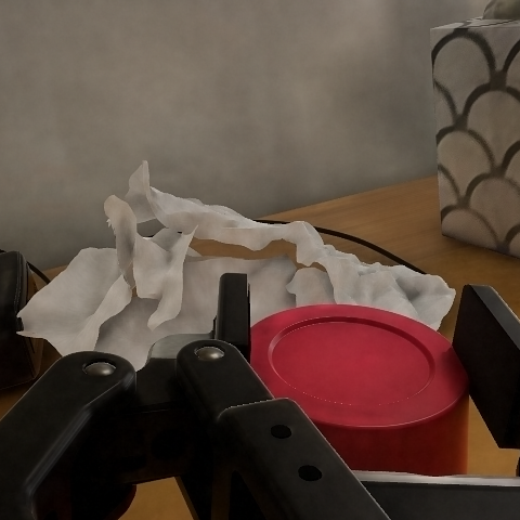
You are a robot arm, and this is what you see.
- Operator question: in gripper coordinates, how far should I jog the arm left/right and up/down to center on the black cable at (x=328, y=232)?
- 1 inch to the right and 3 inches down
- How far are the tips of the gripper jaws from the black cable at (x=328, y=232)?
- ~11 inches
